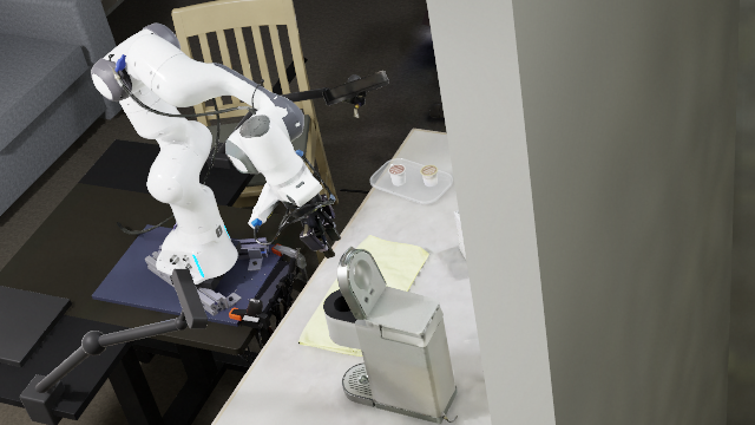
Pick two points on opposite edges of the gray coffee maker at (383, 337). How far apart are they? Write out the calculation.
Real size ≈ 23.8 cm
Opposite edges: (341, 345), (444, 326)
Apparent size = √((444 - 341)² + (345 - 326)²) = 105 px
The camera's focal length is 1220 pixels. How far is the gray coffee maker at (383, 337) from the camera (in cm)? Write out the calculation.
Depth = focal length × real size / apparent size = 1220 × 23.8 / 105 = 276.5 cm
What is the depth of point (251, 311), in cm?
309.6
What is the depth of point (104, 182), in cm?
373.0
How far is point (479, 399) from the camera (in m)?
2.80
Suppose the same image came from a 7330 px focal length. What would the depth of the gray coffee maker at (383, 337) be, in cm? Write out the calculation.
Depth = focal length × real size / apparent size = 7330 × 23.8 / 105 = 1661.5 cm
